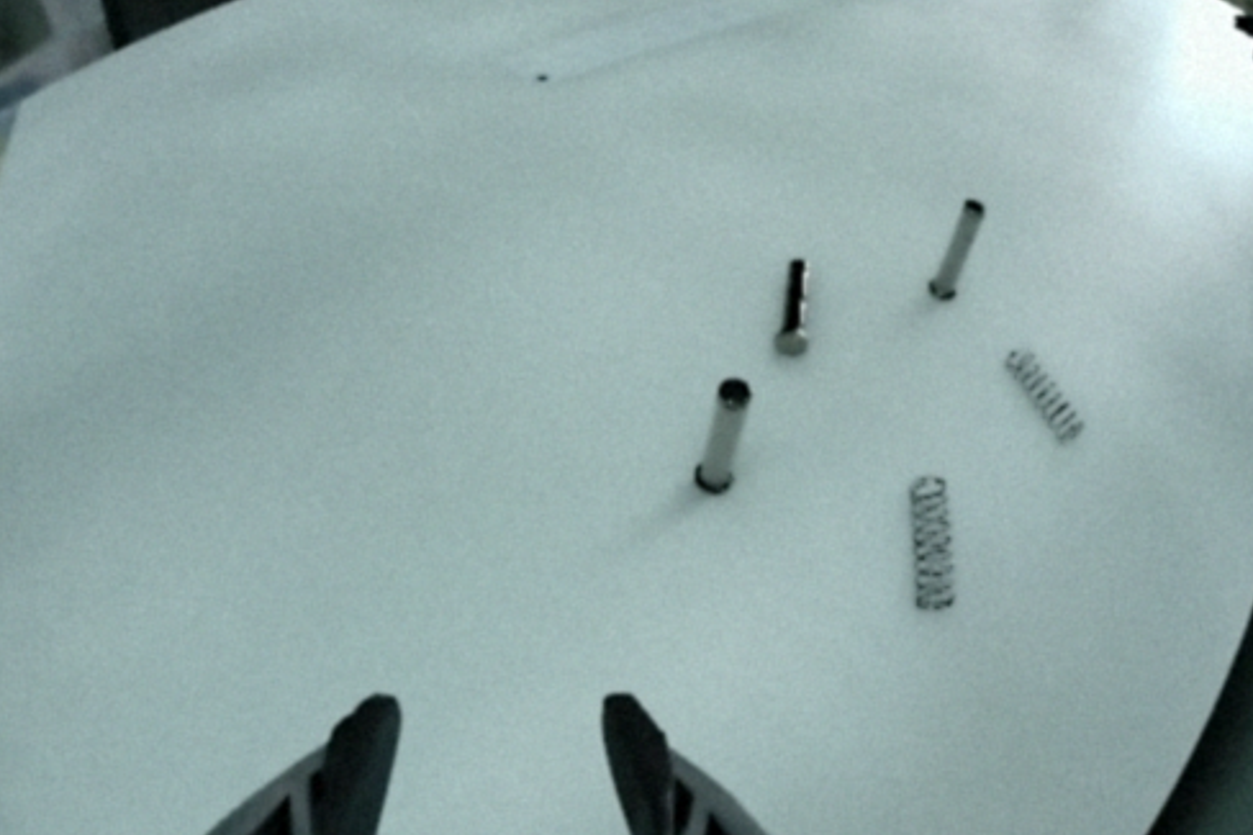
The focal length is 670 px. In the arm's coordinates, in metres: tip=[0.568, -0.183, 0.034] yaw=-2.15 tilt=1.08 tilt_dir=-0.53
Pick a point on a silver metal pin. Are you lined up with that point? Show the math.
Silver metal pin: at (738, 396)
Spot straight below the gripper: (548, 782)
Offset right in the picture ≈ 0.067 m
Offset up in the picture ≈ 0.113 m
Picture right, in the arm's axes = (cos(yaw), sin(yaw)) = (cos(-2.15), sin(-2.15)) = (-0.547, -0.837)
Picture up, in the arm's axes = (-sin(yaw), cos(yaw)) = (0.837, -0.547)
Move = offset right × picture right + offset up × picture up = 0.067 × (-0.547, -0.837) + 0.113 × (0.837, -0.547) = (0.058, -0.118) m
New position = tip + move = (0.568, -0.183) + (0.058, -0.118) = (0.626, -0.301) m
Distance to move = √(0.058² + (-0.118)²) = 0.131 m
Lined up (within 0.02 m)? 0.131 ≥ 0.02, so no
